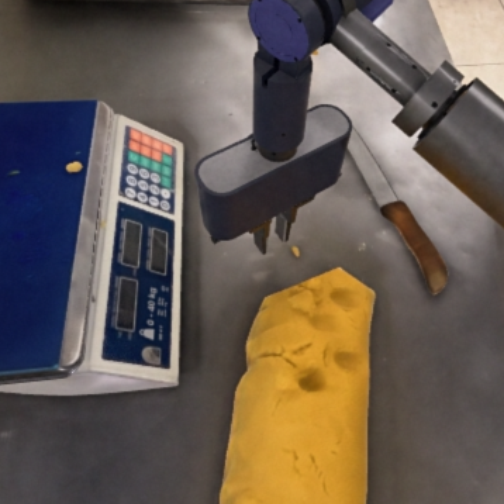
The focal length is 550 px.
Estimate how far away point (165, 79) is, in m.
0.845
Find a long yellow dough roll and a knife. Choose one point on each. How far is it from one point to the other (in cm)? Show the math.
Long yellow dough roll: at (310, 427), depth ≈ 51.1 cm
Knife: at (430, 258), depth ≈ 68.4 cm
Difference across the image ≈ 19.4 cm
Depth difference = 68.4 - 51.1 = 17.3 cm
Straight-line distance = √(difference across the image² + depth difference²) = √(19.4² + 17.3²) = 26.0 cm
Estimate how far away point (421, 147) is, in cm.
40.0
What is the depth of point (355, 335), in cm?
58.5
